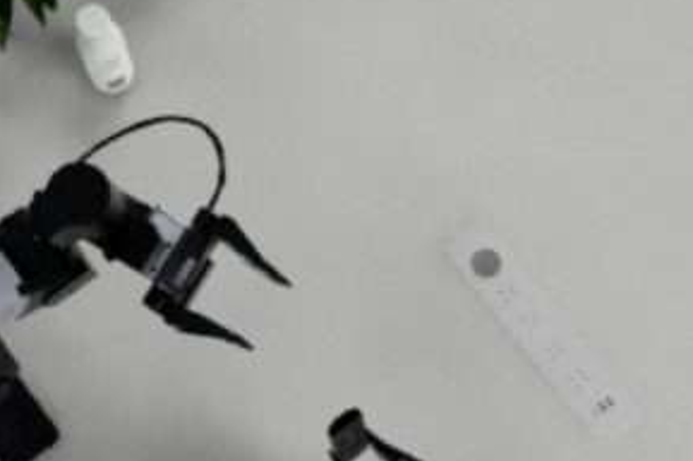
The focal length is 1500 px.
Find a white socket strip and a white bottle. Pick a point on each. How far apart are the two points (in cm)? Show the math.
White socket strip: at (588, 378), depth ~ 166.6 cm
White bottle: at (94, 25), depth ~ 154.8 cm
Offset across the image ~ 64.6 cm
Depth offset = 166.6 - 154.8 = 11.8 cm
Straight-line distance = sqrt(offset across the image**2 + depth offset**2) = sqrt(64.6**2 + 11.8**2) = 65.7 cm
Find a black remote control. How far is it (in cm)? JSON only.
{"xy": [341, 440], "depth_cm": 136.4}
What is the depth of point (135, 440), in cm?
163.0
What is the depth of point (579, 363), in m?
1.669
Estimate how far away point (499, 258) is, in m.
1.688
